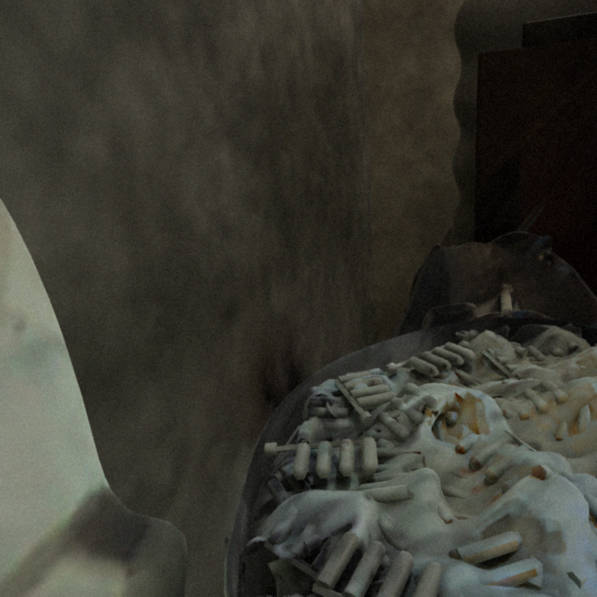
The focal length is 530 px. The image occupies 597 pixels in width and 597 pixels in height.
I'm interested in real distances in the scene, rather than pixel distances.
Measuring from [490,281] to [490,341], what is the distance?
1.147ft

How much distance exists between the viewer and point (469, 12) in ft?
3.43

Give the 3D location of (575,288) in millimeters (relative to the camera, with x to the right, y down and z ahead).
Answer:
(380, -13, 726)

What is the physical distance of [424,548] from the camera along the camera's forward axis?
239mm

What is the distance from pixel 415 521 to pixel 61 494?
0.17 m

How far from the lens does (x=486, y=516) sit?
0.802 ft

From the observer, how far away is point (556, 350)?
42.7 centimetres

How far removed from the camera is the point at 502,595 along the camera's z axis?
20.4cm

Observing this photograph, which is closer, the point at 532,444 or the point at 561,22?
the point at 532,444

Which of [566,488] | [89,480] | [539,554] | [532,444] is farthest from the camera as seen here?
[532,444]

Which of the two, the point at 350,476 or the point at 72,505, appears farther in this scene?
the point at 350,476

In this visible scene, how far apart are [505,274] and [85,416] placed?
0.63 m

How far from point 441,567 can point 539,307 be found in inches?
23.31

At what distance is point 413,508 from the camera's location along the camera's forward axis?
0.838 ft

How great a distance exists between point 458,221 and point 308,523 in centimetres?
104.7

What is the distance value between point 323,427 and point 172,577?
127 millimetres

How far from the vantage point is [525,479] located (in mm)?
248

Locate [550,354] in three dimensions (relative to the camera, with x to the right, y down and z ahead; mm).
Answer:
(206, 46, 432)

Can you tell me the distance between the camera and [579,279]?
2.432 ft

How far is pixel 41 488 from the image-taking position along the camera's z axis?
242 millimetres

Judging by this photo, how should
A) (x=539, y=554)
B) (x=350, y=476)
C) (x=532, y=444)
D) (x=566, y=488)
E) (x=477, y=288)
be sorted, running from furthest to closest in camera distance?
(x=477, y=288) → (x=532, y=444) → (x=350, y=476) → (x=566, y=488) → (x=539, y=554)

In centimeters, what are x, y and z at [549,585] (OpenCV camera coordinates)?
(10.0, 11.4, 21.0)

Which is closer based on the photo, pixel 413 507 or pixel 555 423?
pixel 413 507
